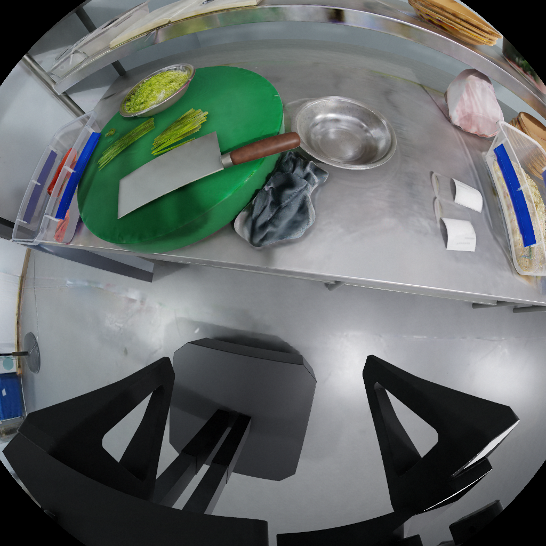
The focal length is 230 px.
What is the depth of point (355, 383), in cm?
100.7
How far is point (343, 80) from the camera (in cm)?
41.1
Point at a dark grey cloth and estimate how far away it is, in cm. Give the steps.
Location: (267, 215)
Edges: (263, 187), (311, 225)
Size in the image = √((311 - 263)² + (225 - 187)²) = 61 px
Actual size ≈ 9.6 cm
Distance = focal length × actual size / size in the image = 230 × 9.6 / 61 = 36.2 cm
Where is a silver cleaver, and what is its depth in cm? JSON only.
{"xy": [183, 159], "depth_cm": 30.8}
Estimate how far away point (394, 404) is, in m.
0.958
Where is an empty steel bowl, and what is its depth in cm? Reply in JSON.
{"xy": [322, 121], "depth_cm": 37.6}
